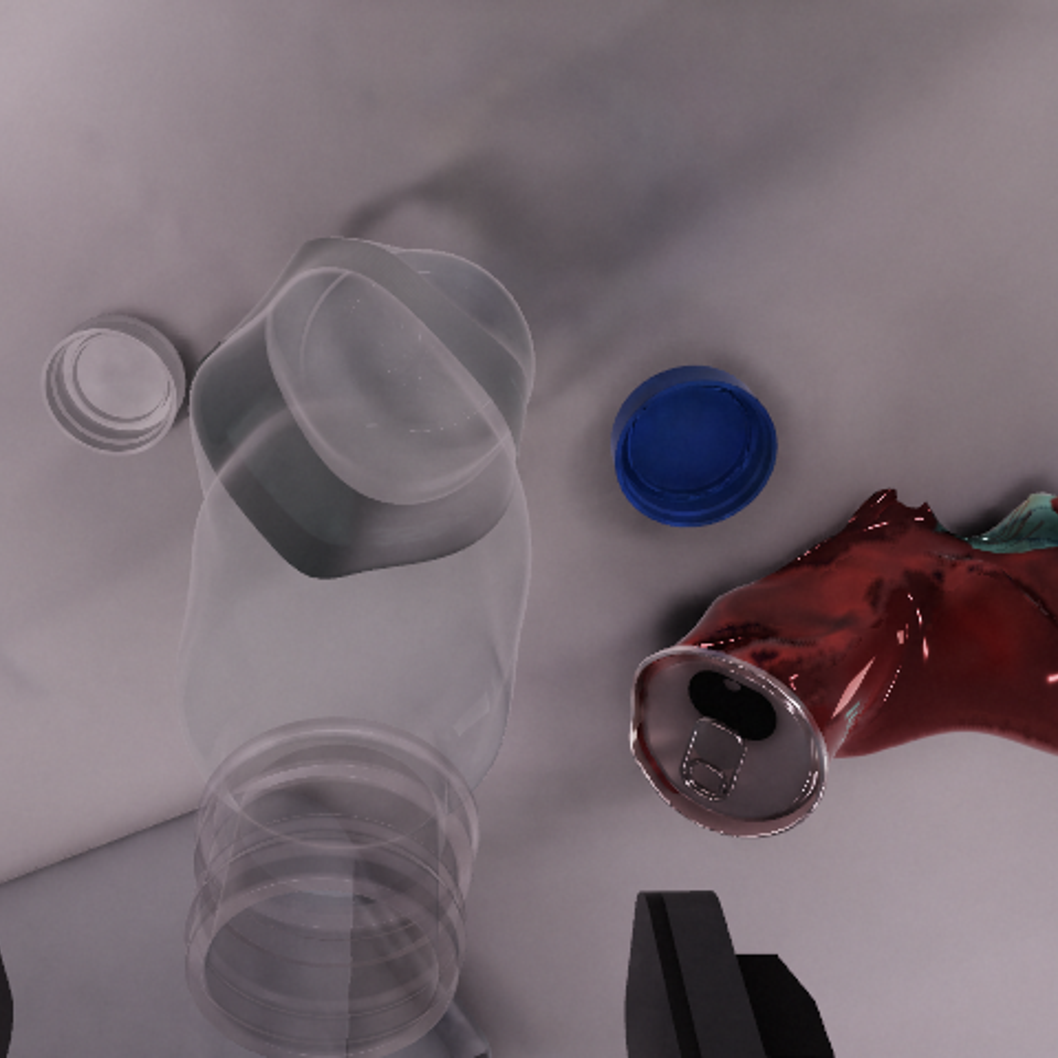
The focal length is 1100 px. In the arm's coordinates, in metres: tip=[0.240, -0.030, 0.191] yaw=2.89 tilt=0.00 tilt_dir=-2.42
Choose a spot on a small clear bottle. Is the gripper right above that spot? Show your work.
Small clear bottle: at (338, 688)
Where the gripper would land: (392, 351)
Error right in the image: about 0.001 m
Error up in the image: about 0.013 m (as if seen from straight overhead; perspective puts the point's pixel below the landing spot)
Image right, in the arm's axes = (cos(yaw), sin(yaw)) = (cos(2.89), sin(2.89)) = (-0.969, 0.249)
Image up, in the arm's axes = (-sin(yaw), cos(yaw)) = (-0.249, -0.969)
Move = error right * image right + error up * image up = 0.001 * (-0.969, 0.249) + 0.013 * (-0.249, -0.969) = (-0.004, -0.012) m
Target = tip + move = (0.240, -0.030) + (-0.004, -0.012) = (0.236, -0.042) m
Distance to move = sqrt((-0.004)^2 + (-0.012)^2) = 0.013 m
Lined up (within 0.02 m)? 0.013 < 0.02, so yes
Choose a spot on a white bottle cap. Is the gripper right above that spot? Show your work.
White bottle cap: at (95, 389)
Where the gripper would land: (392, 351)
Error right in the image: about -0.074 m
Error up in the image: about -0.012 m
Image right, in the arm's axes = (cos(yaw), sin(yaw)) = (cos(2.89), sin(2.89)) = (-0.969, 0.249)
Image up, in the arm's axes = (-sin(yaw), cos(yaw)) = (-0.249, -0.969)
Move = error right * image right + error up * image up = -0.074 * (-0.969, 0.249) + (-0.012) * (-0.249, -0.969) = (0.075, -0.007) m
Target = tip + move = (0.240, -0.030) + (0.075, -0.007) = (0.315, -0.037) m
Distance to move = sqrt(0.075^2 + (-0.007)^2) = 0.075 m
Lined up (within 0.02 m)? 0.075 >= 0.02, so no
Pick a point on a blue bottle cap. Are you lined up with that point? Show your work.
Blue bottle cap: at (715, 426)
Where the gripper would land: (392, 351)
Error right in the image: about 0.081 m
Error up in the image: about -0.022 m
Image right, in the arm's axes = (cos(yaw), sin(yaw)) = (cos(2.89), sin(2.89)) = (-0.969, 0.249)
Image up, in the arm's axes = (-sin(yaw), cos(yaw)) = (-0.249, -0.969)
Move = error right * image right + error up * image up = 0.081 * (-0.969, 0.249) + (-0.022) * (-0.249, -0.969) = (-0.073, 0.041) m
Target = tip + move = (0.240, -0.030) + (-0.073, 0.041) = (0.167, 0.011) m
Distance to move = sqrt((-0.073)^2 + 0.041^2) = 0.084 m
Lined up (within 0.02 m)? 0.084 >= 0.02, so no
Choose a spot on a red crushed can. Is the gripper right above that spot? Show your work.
Red crushed can: at (787, 677)
Where the gripper would land: (392, 351)
Error right in the image: about 0.093 m
Error up in the image: about -0.066 m
Image right, in the arm's axes = (cos(yaw), sin(yaw)) = (cos(2.89), sin(2.89)) = (-0.969, 0.249)
Image up, in the arm's axes = (-sin(yaw), cos(yaw)) = (-0.249, -0.969)
Move = error right * image right + error up * image up = 0.093 * (-0.969, 0.249) + (-0.066) * (-0.249, -0.969) = (-0.074, 0.087) m
Target = tip + move = (0.240, -0.030) + (-0.074, 0.087) = (0.166, 0.057) m
Distance to move = sqrt((-0.074)^2 + 0.087^2) = 0.114 m
Lined up (within 0.02 m)? 0.114 >= 0.02, so no
